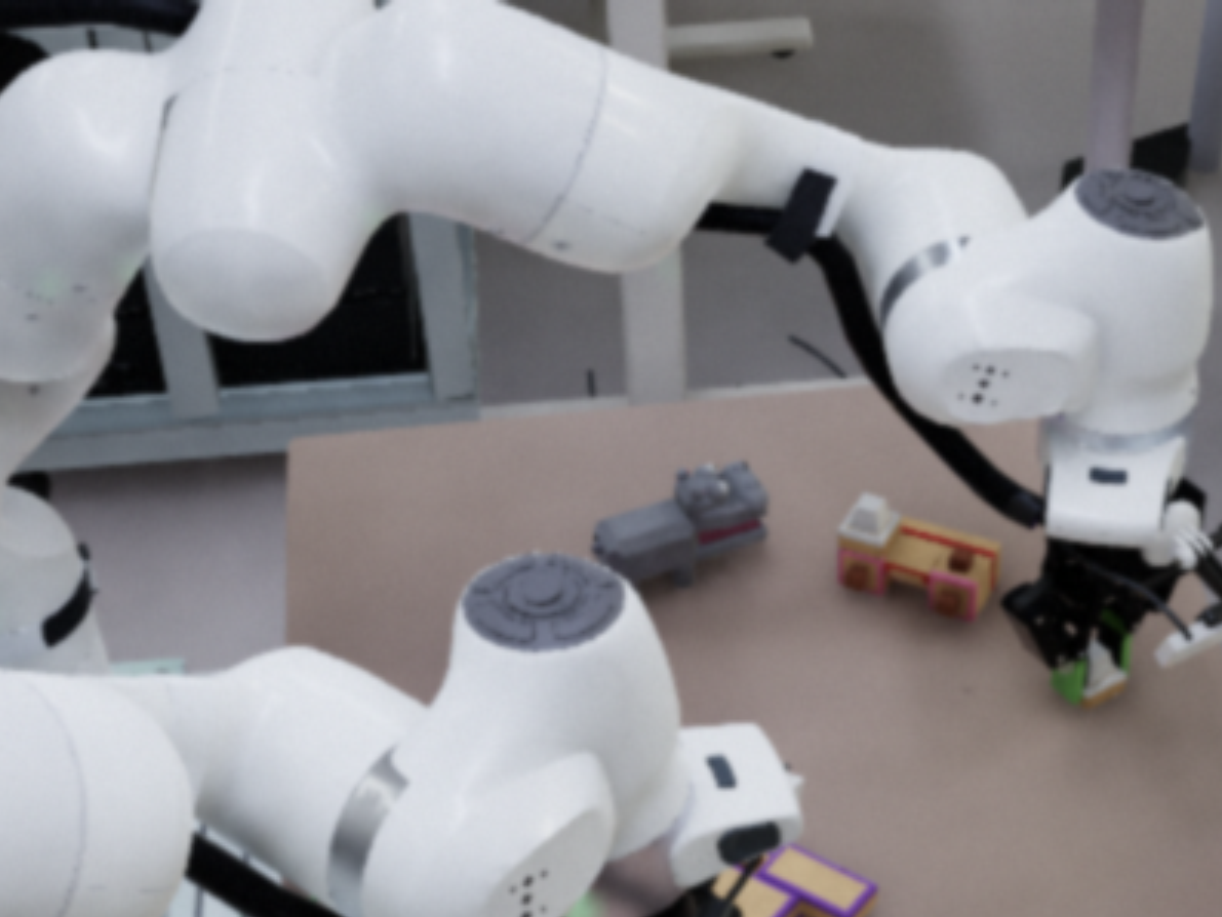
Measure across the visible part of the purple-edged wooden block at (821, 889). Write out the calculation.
Actual span ~ 6.5 cm
Opposite edges: (767, 862), (867, 912)
Span in the image = sqrt((867 - 767)**2 + (912 - 862)**2) = 112 px
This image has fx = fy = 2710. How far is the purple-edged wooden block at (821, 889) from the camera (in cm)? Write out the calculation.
Distance from the camera = focal length * actual span / span in the image = 2710 * 6.5 / 112 = 157.3 cm
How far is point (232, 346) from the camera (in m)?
3.148
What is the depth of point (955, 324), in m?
1.450
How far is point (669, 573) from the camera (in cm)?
180.4
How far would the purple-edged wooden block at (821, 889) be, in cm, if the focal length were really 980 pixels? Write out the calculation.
Distance from the camera = focal length * actual span / span in the image = 980 * 6.5 / 112 = 56.9 cm
